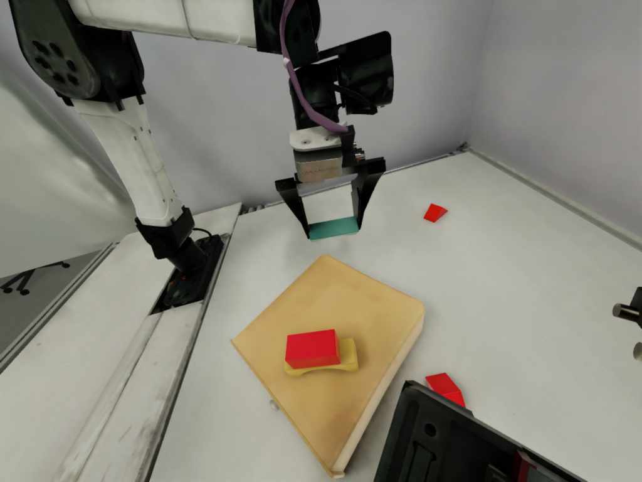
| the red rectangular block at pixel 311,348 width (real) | 3.4 cm |
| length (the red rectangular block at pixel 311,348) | 5.3 cm |
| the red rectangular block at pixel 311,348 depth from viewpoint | 20.9 cm |
